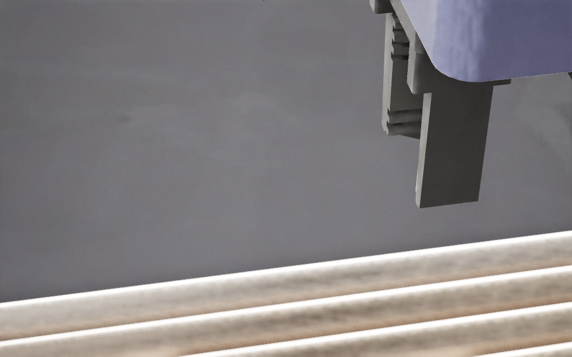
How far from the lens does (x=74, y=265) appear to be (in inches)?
21.68

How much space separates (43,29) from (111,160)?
0.082 meters

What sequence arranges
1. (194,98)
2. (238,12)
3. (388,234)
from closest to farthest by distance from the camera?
(388,234)
(194,98)
(238,12)

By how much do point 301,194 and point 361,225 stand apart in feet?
0.077

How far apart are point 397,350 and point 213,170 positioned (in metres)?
0.111

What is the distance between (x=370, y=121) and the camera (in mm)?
612

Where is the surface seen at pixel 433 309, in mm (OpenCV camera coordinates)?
(41, 37, 520)

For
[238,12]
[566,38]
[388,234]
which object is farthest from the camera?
[238,12]

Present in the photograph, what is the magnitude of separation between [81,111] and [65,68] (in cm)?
2.7

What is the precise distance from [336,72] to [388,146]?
4.5 cm

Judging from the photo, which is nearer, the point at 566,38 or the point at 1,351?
the point at 566,38

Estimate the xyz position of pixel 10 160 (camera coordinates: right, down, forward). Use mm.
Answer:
(-88, -6, 592)

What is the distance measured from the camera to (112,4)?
66.8 centimetres

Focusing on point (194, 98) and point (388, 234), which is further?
point (194, 98)

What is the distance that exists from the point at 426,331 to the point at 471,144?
6.8 centimetres

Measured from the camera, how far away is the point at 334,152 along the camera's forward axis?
598 mm

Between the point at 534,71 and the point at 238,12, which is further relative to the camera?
the point at 238,12

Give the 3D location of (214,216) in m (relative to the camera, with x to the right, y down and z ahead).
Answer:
(-0.022, 0.012, 0.570)

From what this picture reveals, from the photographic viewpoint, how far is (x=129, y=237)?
22.10 inches

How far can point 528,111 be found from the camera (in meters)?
0.616

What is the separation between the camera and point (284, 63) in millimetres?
638

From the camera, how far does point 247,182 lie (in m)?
0.584

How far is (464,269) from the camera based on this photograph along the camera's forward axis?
534mm
